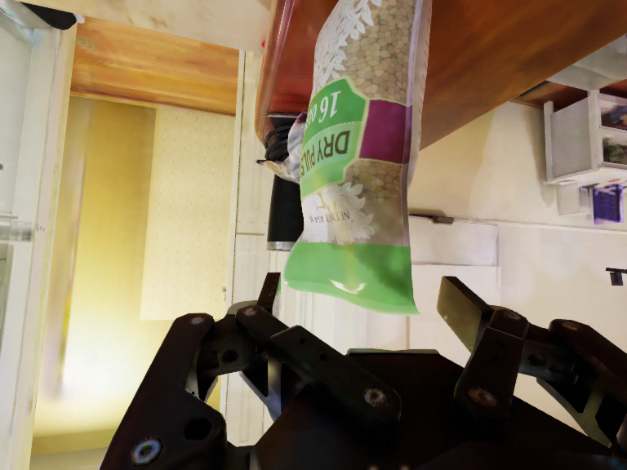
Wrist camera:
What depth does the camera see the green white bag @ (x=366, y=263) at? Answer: approx. 15.5 centimetres
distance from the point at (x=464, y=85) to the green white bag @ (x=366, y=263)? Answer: approx. 26.7 centimetres
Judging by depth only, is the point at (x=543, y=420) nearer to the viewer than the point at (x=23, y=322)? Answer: yes
